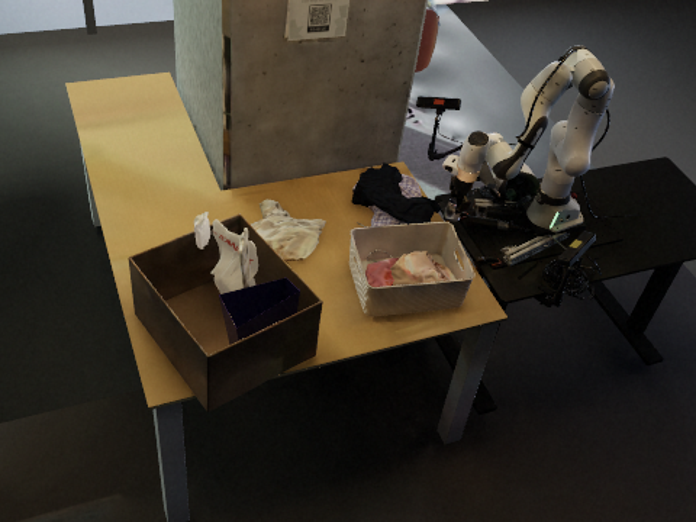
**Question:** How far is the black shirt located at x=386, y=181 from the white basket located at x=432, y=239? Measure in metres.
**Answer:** It's about 0.34 m.

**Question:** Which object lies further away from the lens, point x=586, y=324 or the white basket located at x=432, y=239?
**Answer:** My answer is point x=586, y=324.

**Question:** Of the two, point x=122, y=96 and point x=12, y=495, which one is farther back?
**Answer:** That would be point x=122, y=96.

